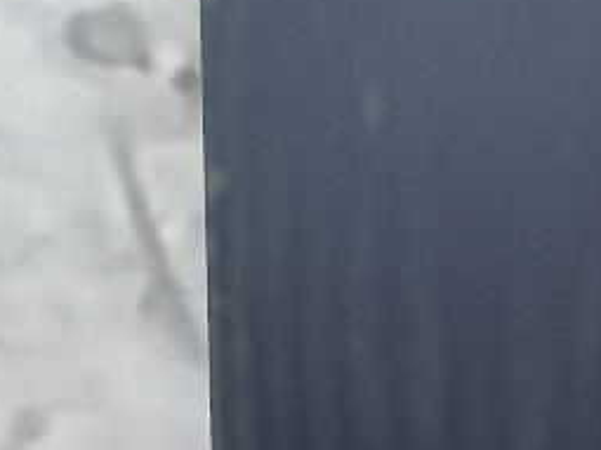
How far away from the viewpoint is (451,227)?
18.6cm

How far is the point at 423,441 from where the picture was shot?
0.656 ft

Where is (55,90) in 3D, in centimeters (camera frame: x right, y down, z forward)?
(-3.2, -1.7, 23.5)

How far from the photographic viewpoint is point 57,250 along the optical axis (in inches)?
9.76

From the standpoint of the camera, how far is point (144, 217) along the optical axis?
0.244 m

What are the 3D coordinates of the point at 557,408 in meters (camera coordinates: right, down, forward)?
(0.028, 0.020, 0.196)

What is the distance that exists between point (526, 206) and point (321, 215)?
21mm

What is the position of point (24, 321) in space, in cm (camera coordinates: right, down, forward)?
(-3.8, 1.3, 25.4)

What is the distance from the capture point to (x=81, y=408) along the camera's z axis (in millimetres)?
261

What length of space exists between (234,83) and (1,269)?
8.1cm

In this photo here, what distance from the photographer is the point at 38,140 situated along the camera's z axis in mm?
239

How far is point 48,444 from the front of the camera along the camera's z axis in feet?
0.869

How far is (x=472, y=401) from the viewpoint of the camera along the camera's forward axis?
0.197 meters

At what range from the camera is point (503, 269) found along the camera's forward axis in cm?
18.8
